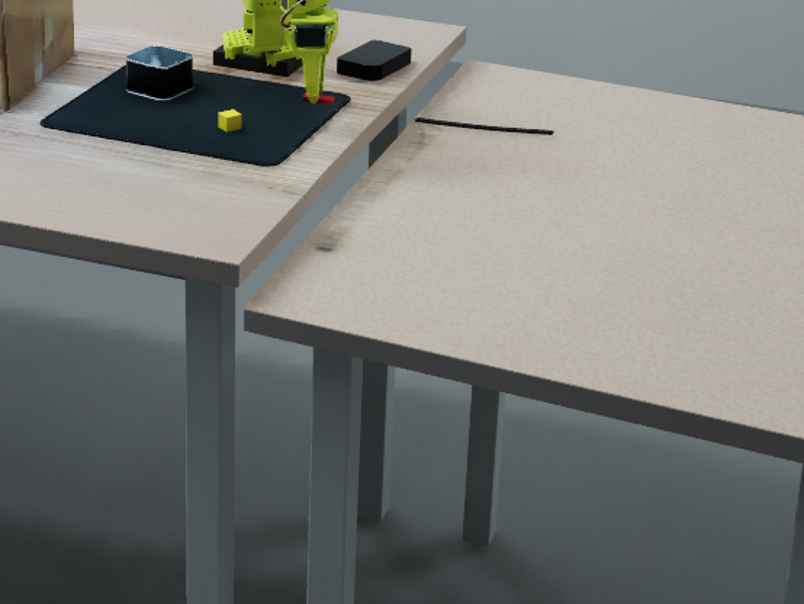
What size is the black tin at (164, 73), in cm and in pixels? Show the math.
True span ≈ 7.7 cm
Edges: (126, 73), (193, 73)
Span in the image = 193 − 126 = 67 px
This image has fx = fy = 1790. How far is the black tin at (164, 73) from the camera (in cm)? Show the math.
Distance = focal length × true span / span in the image = 1790 × 7.7 / 67 = 205.7 cm
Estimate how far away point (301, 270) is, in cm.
178.2
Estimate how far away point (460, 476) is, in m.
2.716
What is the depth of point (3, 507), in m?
2.606
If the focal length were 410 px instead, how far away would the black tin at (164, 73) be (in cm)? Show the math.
Distance = focal length × true span / span in the image = 410 × 7.7 / 67 = 47.1 cm
